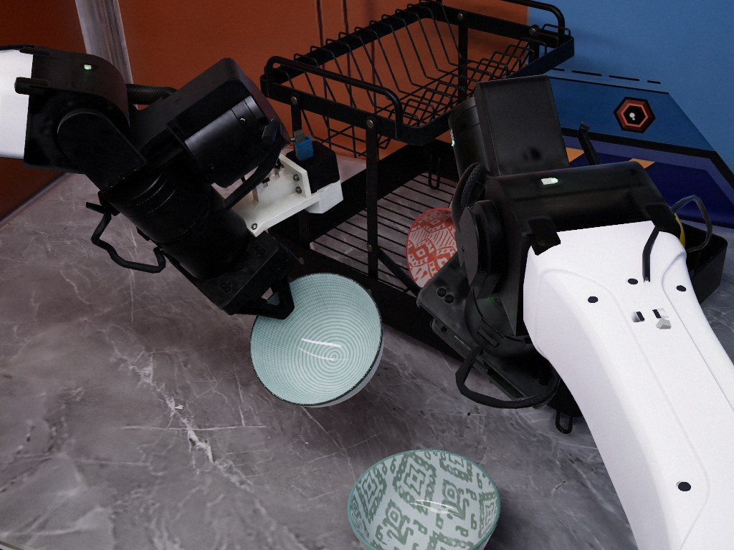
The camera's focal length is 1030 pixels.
Give the depth of the black dish rack @ (422, 137) relative to the camera.
a. 163.2 cm b. 49.8 cm c. 295.5 cm d. 90.2 cm
=> d
Which has the lower depth value, the light green ceramic bowl @ (351, 331) or the spot at pixel (141, 399)?
a. the spot at pixel (141, 399) b. the light green ceramic bowl @ (351, 331)
=> b
Of the spot at pixel (540, 495) and the spot at pixel (52, 342), which has the smaller depth?
a. the spot at pixel (540, 495) b. the spot at pixel (52, 342)
=> a
